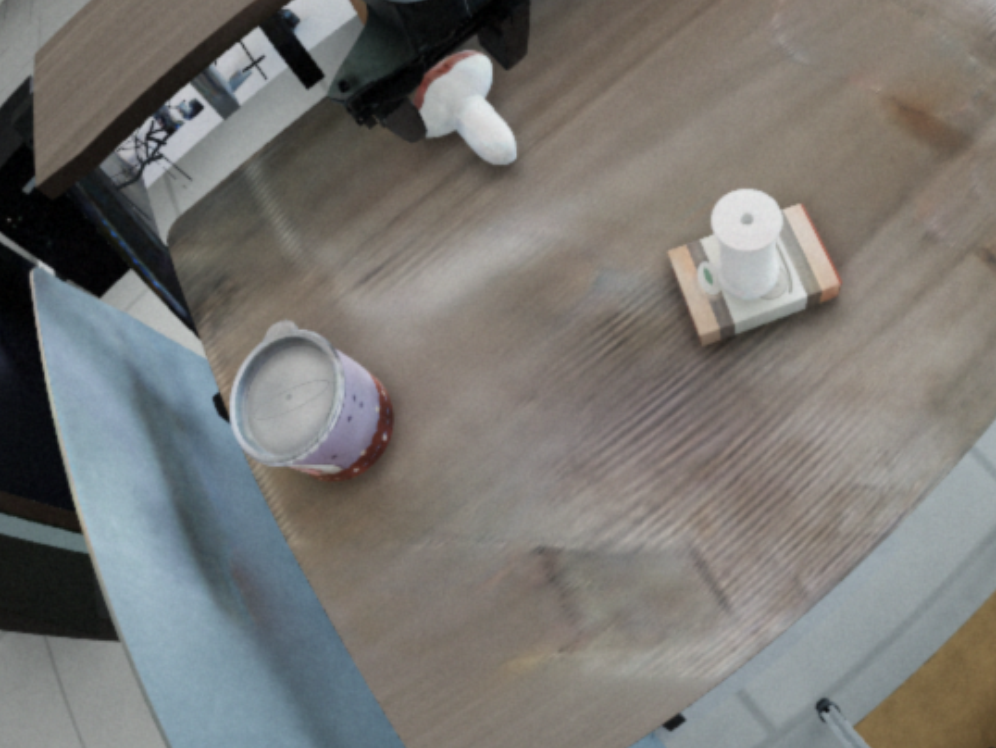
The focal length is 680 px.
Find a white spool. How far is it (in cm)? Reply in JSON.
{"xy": [737, 215], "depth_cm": 27.4}
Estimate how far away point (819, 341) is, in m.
0.305
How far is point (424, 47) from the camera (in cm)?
26.4
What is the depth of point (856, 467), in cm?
27.6
